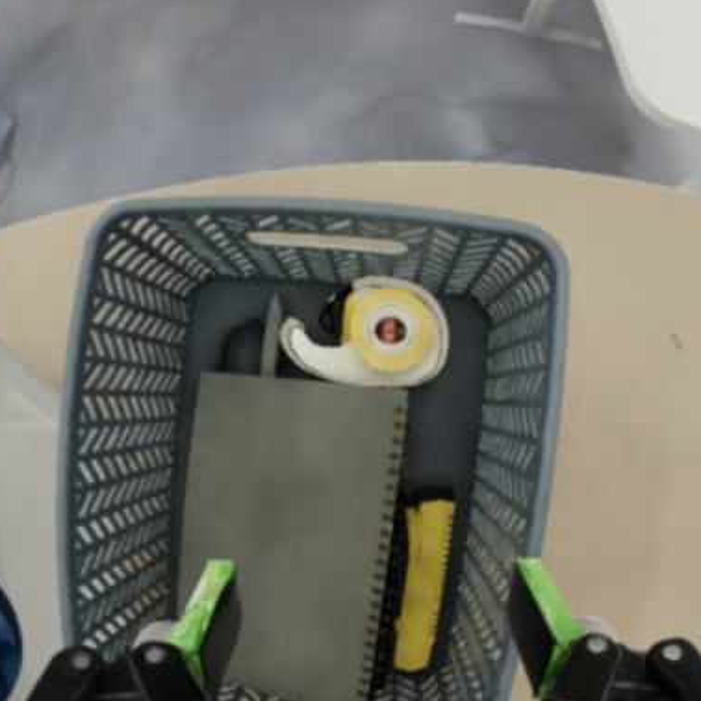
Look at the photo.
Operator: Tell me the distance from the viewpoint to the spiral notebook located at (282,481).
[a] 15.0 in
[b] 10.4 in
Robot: [b]
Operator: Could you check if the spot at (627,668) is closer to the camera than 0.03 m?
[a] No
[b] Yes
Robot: [a]
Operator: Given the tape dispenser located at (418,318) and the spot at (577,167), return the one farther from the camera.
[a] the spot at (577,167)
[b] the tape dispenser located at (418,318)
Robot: [a]
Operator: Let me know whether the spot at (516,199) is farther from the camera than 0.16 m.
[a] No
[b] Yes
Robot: [b]
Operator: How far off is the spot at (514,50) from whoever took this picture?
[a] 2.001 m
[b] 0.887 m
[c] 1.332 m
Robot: [c]
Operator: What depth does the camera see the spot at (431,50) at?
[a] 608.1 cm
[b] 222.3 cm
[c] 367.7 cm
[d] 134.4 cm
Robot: [d]
